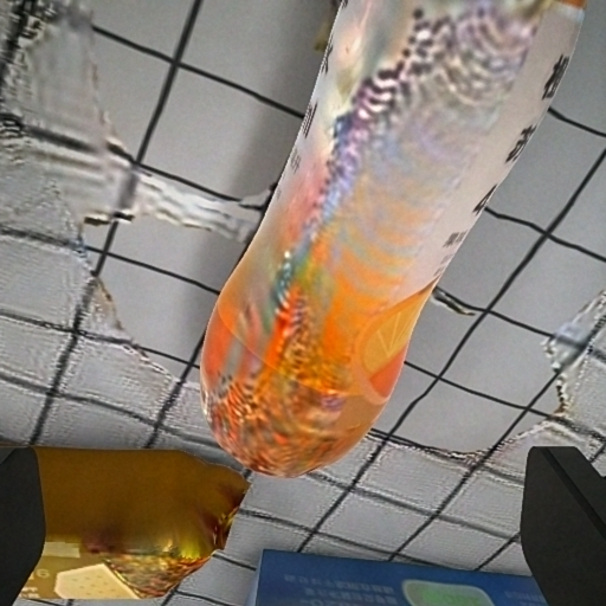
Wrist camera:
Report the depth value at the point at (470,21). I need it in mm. 135 mm or so.
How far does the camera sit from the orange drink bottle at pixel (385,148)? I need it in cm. It's about 14.9 cm away.
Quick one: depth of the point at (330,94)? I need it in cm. About 15.8 cm.
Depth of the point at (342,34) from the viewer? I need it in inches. Somewhere near 6.0 in.
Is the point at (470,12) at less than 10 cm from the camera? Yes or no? No
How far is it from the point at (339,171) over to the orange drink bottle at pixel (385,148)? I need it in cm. 1.4 cm
